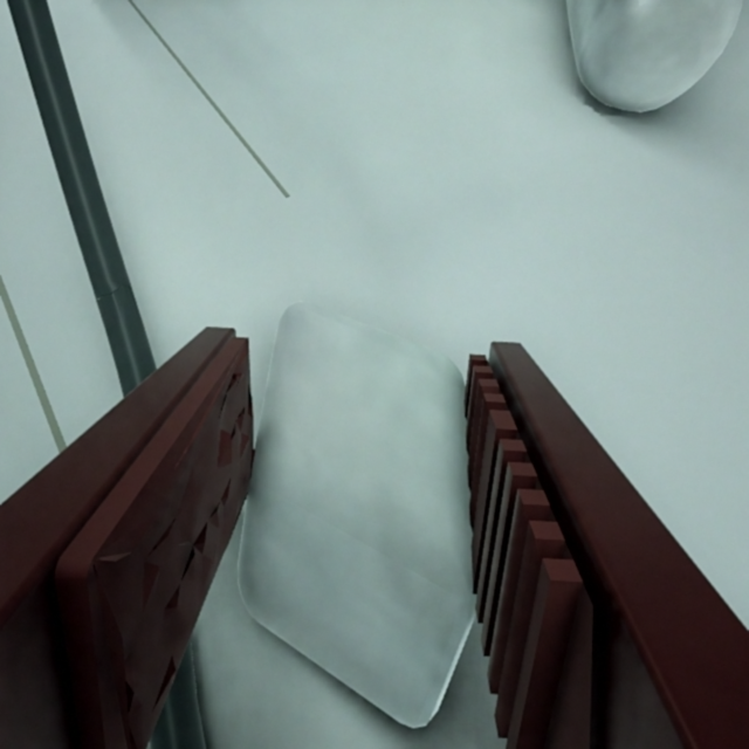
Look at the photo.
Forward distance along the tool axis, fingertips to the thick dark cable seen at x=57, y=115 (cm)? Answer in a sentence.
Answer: In the gripper's forward direction, the gap from the tips to the thick dark cable seen at x=57, y=115 measures 3.7 cm.
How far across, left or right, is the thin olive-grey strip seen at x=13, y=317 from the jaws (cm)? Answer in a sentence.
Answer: The lateral offset of the thin olive-grey strip seen at x=13, y=317 from the gripper fingertips is 7.1 cm left.
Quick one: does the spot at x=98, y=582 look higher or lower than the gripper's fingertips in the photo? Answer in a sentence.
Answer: In the photo, the spot at x=98, y=582 appears lower than the gripper's fingertips.
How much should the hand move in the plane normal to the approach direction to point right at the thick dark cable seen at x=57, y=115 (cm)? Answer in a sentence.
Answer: To point right at the thick dark cable seen at x=57, y=115, I need to shift 5.3 cm left and 3.8 cm up.
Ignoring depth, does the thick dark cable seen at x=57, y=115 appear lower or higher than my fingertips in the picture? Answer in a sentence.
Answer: The thick dark cable seen at x=57, y=115 is higher in the picture.
